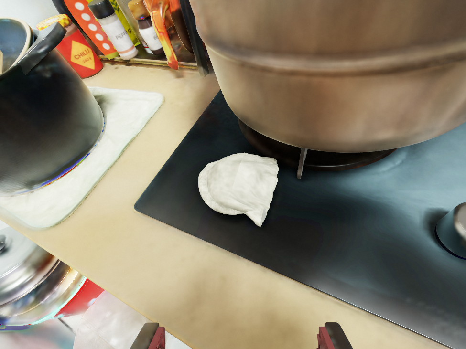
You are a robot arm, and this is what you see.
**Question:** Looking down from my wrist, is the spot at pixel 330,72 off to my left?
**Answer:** no

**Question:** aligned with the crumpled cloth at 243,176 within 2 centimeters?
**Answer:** no

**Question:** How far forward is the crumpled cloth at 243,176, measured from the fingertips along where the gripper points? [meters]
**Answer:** 0.145 meters

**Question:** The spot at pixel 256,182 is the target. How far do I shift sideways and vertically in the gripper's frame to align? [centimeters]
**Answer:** right: 1.3 centimeters, up: 3.3 centimeters

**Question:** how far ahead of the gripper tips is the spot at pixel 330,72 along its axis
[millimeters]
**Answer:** 49 millimeters

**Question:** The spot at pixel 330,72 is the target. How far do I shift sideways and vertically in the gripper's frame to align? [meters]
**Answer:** right: 0.047 meters, up: 0.112 meters

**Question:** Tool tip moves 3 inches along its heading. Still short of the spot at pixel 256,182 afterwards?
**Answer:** yes

